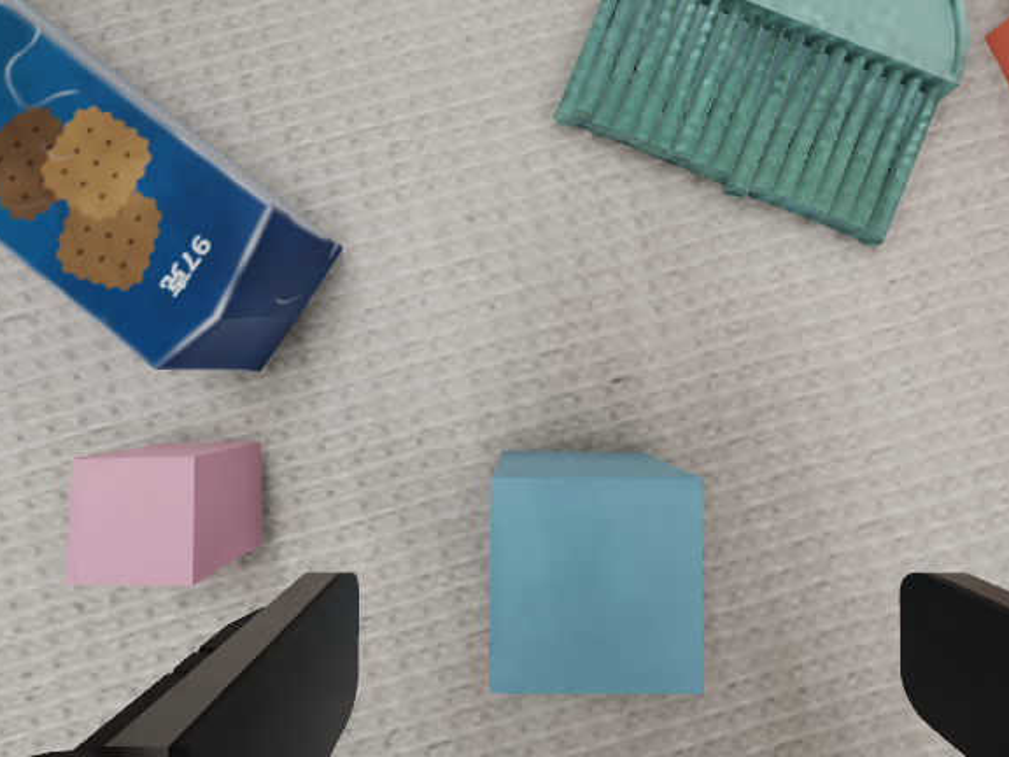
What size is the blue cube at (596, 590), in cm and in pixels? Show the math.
Actual size ≈ 6.1 cm
Edges: (596, 452), (596, 693)
Apparent size = 693 − 452 = 241 px
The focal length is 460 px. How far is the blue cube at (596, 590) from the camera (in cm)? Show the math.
Depth = focal length × actual size ÷ apparent size = 460 × 6.1 ÷ 241 = 11.6 cm
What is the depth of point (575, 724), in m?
0.156
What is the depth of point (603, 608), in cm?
10.9
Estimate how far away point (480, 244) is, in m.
0.164
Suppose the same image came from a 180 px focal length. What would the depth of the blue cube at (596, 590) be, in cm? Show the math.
Depth = focal length × actual size ÷ apparent size = 180 × 6.1 ÷ 241 = 4.6 cm
